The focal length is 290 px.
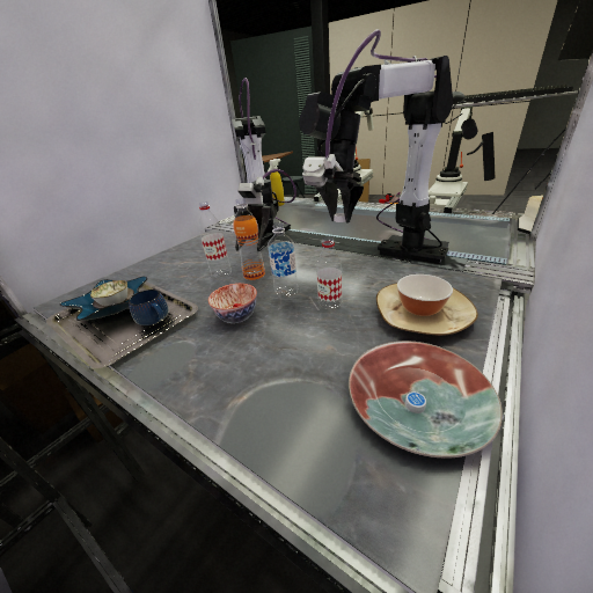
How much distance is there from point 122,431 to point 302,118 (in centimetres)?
131.5

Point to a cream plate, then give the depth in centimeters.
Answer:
(388, 306), 68.0 centimeters

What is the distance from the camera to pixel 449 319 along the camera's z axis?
0.629 meters

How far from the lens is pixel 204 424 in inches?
18.57

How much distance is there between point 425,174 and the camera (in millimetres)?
765

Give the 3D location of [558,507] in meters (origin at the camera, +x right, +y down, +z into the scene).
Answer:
(0.245, 0.197, 0.273)

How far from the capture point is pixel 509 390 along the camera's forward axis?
528mm

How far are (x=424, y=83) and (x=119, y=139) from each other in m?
0.953

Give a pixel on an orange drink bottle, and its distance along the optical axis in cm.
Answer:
[248,239], 76.5 cm

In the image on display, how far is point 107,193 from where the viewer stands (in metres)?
1.000

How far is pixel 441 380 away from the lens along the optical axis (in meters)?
0.497

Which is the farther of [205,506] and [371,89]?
[205,506]

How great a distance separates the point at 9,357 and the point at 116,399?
64.25 inches

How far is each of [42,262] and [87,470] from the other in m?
1.077

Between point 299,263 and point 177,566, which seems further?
point 177,566

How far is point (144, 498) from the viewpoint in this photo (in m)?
1.259

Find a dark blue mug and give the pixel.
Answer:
[149,307]

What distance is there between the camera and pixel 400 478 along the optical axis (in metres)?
0.377

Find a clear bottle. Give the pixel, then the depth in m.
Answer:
(324,263), 0.649 m

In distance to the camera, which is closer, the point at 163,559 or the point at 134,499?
the point at 163,559

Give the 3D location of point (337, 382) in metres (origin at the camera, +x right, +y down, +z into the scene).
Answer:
(0.073, 0.153, 0.518)
